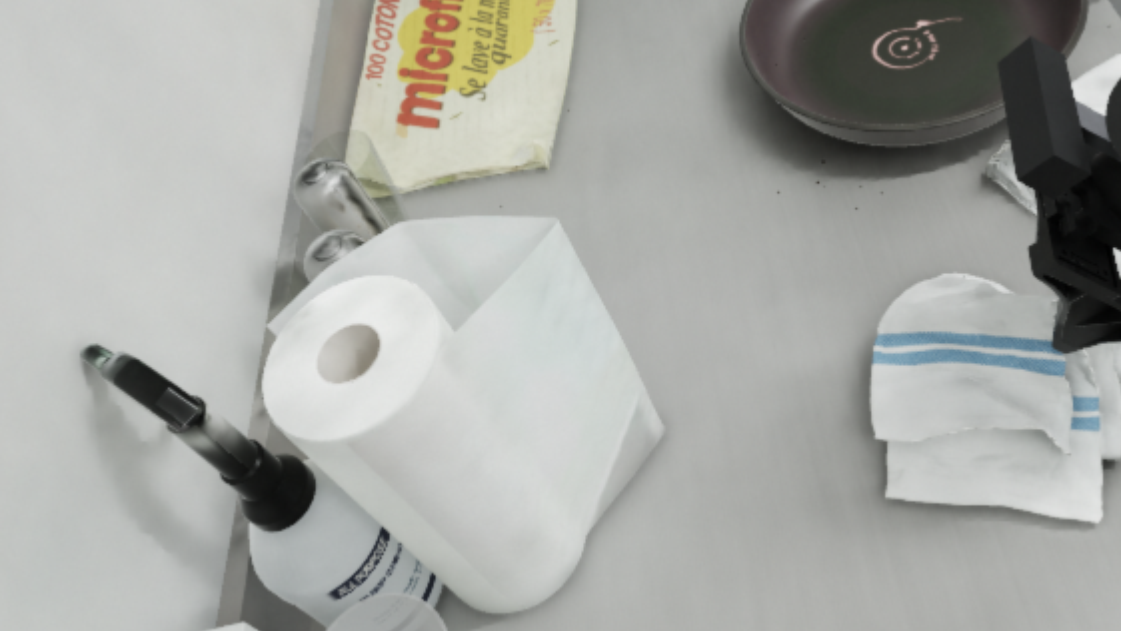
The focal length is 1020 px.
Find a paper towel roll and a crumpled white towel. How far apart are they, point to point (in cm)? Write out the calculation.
Paper towel roll: at (458, 436), depth ~ 60.6 cm
Crumpled white towel: at (1006, 422), depth ~ 69.3 cm
Difference across the image ~ 36.3 cm
Depth difference = 69.3 - 60.6 = 8.7 cm
Total distance = sqrt(difference across the image**2 + depth difference**2) = sqrt(36.3**2 + 8.7**2) = 37.3 cm
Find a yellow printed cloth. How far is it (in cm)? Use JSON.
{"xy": [426, 58], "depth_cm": 123.0}
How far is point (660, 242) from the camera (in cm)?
94.5
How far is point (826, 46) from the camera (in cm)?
103.6
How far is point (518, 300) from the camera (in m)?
0.617
